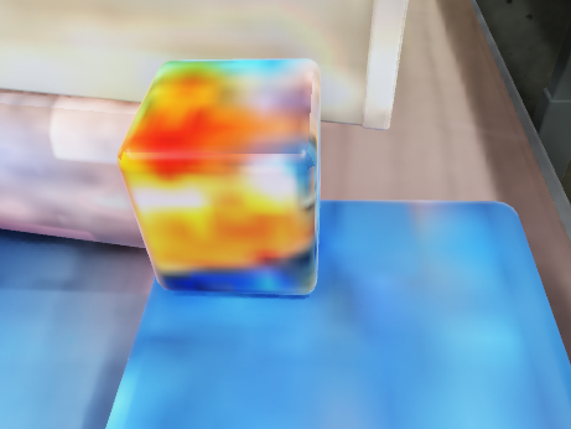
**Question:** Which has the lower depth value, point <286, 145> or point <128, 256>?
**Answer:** point <286, 145>

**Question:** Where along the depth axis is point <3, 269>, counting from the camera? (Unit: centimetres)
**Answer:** 17.8

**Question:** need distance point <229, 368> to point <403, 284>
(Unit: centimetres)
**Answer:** 4.2

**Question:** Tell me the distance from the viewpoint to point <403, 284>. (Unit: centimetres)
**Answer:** 11.7

